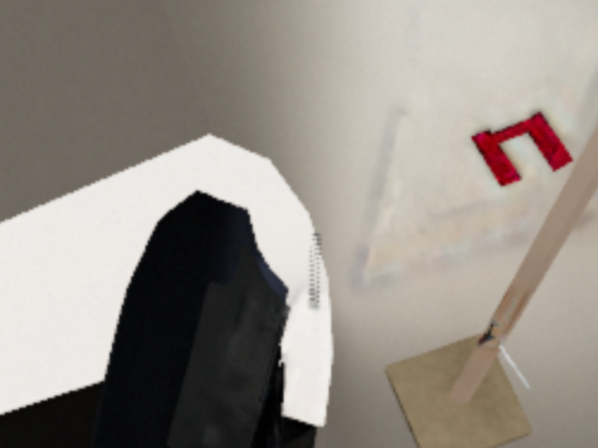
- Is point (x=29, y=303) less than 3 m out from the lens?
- yep
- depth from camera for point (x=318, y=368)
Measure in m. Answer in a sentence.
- Point (x=318, y=368) is at a depth of 1.43 m.
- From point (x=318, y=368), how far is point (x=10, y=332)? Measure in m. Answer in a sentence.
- A string stretched from point (x=318, y=368) to point (x=10, y=332) would measure 0.36 m.
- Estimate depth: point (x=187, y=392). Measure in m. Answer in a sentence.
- Looking through the camera, point (x=187, y=392) is about 1.36 m away.
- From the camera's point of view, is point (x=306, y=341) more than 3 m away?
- nope
